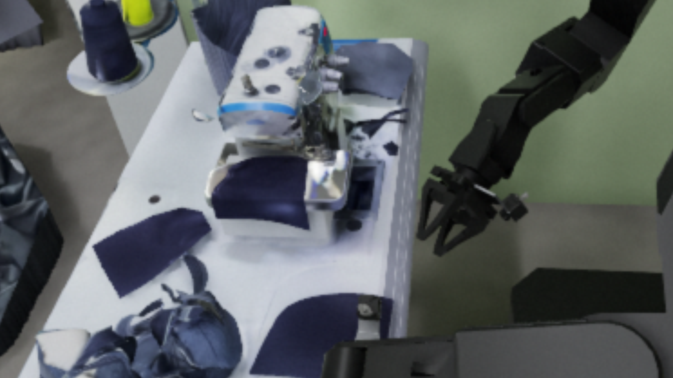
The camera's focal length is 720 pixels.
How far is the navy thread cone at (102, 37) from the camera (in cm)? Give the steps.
Real span ≈ 12.7 cm
Endpoints: (89, 0), (118, 79)
Apparent span = √((118 − 89)² + (79 − 0)²) = 84 px
Distance = focal length × real span / apparent span = 720 × 12.7 / 84 = 108.9 cm
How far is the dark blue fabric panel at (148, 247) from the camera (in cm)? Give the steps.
Real span ≈ 17.7 cm
Endpoints: (105, 272), (205, 217)
Apparent span = √((205 − 105)² + (272 − 217)²) = 114 px
Distance = focal length × real span / apparent span = 720 × 17.7 / 114 = 111.8 cm
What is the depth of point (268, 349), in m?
0.982
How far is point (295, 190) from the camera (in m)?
1.066
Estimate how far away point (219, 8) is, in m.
1.450
